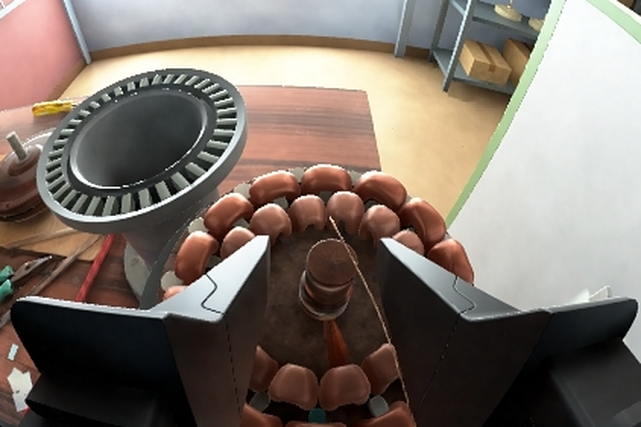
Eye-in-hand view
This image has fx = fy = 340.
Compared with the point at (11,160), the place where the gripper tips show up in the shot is lower.
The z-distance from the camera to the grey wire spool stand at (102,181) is 24 cm.
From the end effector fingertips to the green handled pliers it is 41 cm.
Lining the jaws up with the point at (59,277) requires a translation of 29 cm to the left and 15 cm down.
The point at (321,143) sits 36 cm from the gripper's fingertips.
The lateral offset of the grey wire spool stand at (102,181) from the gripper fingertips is 16 cm to the left.
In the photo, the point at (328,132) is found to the right of the gripper.
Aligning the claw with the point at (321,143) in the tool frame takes 3 cm to the right and 4 cm down.
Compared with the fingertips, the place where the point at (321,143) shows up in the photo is higher.
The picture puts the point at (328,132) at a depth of 45 cm.
